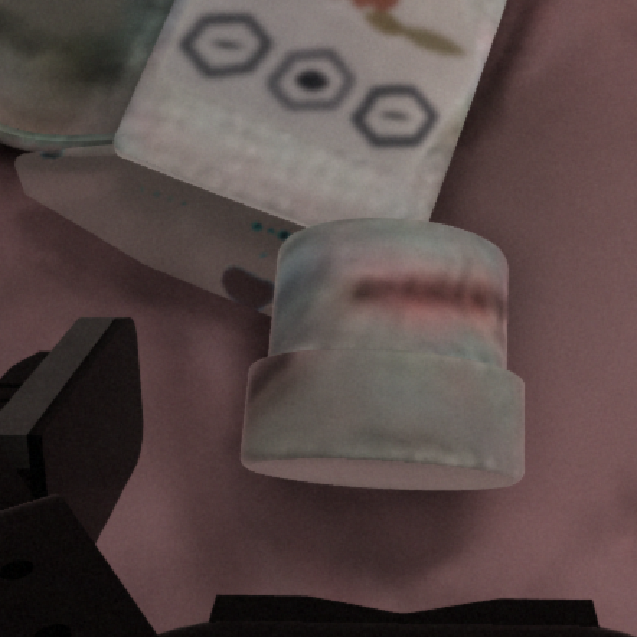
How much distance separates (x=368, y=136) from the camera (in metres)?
0.234

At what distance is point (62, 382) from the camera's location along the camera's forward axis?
12.8cm

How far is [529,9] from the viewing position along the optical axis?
251 mm

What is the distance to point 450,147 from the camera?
0.237 metres

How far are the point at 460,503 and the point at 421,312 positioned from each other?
64 mm

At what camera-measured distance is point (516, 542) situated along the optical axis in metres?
0.239

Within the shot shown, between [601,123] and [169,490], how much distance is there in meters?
0.132

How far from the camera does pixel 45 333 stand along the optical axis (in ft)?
0.812

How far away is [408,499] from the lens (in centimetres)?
24.1

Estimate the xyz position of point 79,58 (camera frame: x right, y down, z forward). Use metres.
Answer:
(-0.056, -0.061, 0.245)

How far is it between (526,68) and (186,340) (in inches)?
4.08

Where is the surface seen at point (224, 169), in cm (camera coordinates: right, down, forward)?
(-2.1, -3.3, 23.0)

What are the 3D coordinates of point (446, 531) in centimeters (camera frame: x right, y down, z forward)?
(2.9, 4.7, 24.0)

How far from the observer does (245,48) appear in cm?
23.1

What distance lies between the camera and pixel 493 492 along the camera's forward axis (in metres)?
0.241
